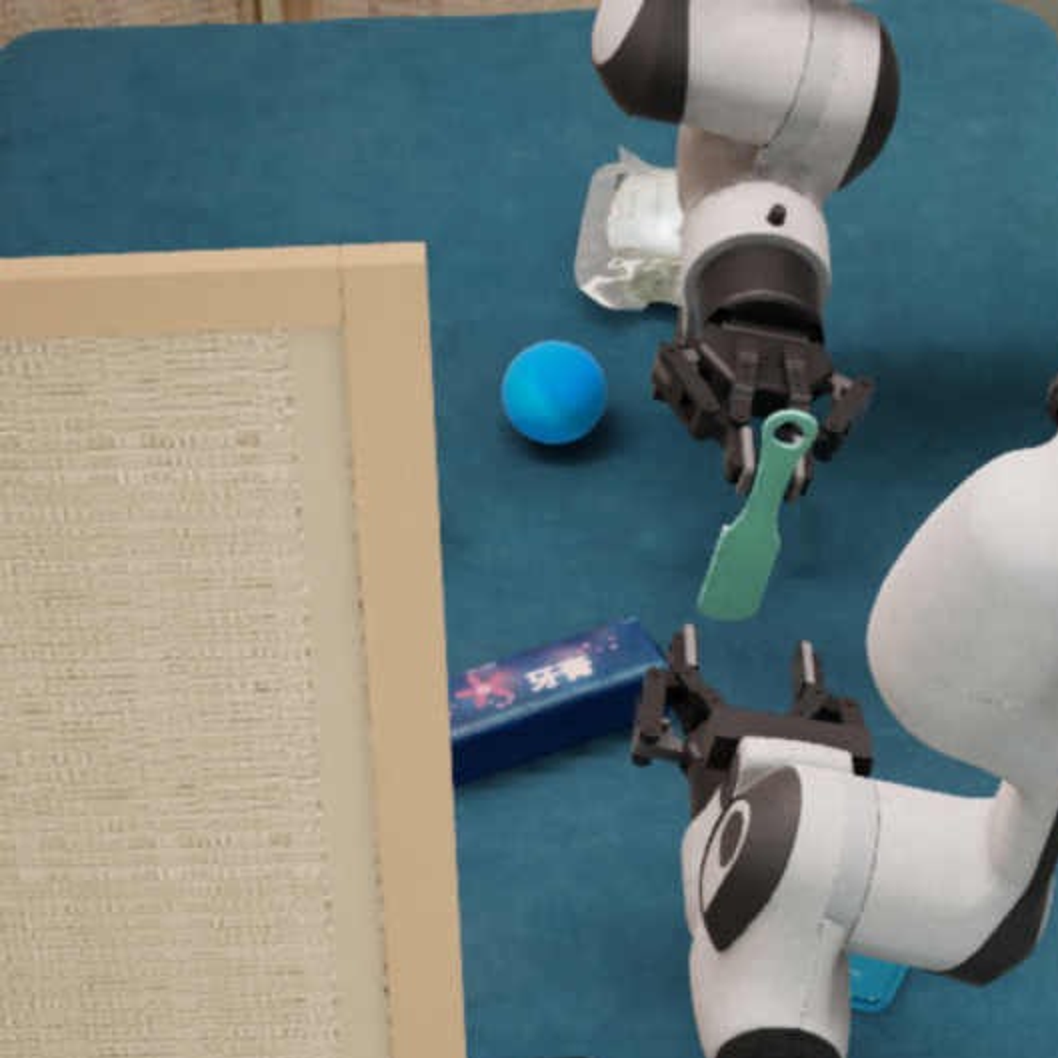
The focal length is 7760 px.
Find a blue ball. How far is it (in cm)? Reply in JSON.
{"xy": [575, 397], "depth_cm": 475.7}
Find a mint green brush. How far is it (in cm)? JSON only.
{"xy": [745, 589], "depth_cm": 453.5}
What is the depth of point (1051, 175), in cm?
499.0
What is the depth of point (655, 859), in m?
4.539
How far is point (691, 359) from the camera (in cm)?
452.2
